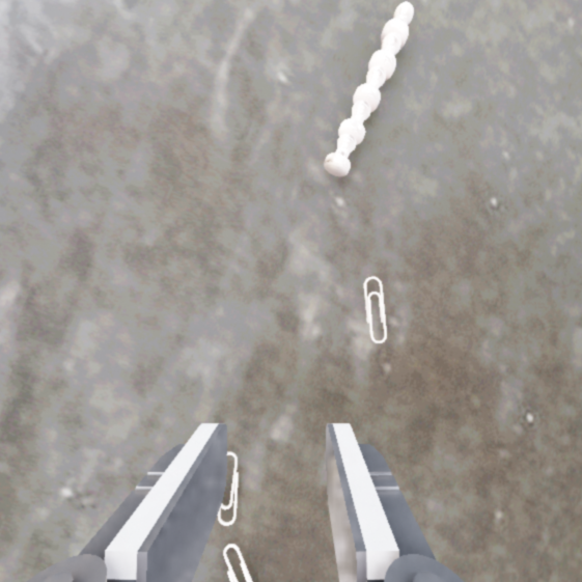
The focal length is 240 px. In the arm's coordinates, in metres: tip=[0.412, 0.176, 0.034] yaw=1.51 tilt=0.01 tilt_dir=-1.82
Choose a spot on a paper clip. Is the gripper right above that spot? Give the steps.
Paper clip: pixel (367, 303)
Going straight down, the gripper lands at: (284, 403)
Gap right in the image ≈ 0.036 m
Gap up in the image ≈ 0.043 m
Image right, in the arm's axes = (cos(yaw), sin(yaw)) = (cos(1.51), sin(1.51)) = (0.061, 0.998)
Image up, in the arm's axes = (-sin(yaw), cos(yaw)) = (-0.998, 0.061)
Move = gap right × image right + gap up × image up = 0.036 × (0.061, 0.998) + 0.043 × (-0.998, 0.061) = (-0.041, 0.039) m
New position = tip + move = (0.412, 0.176) + (-0.041, 0.039) = (0.371, 0.215) m
Distance to move = √((-0.041)² + 0.039²) = 0.057 m
Lined up (within 0.02 m)? 0.057 ≥ 0.02, so no
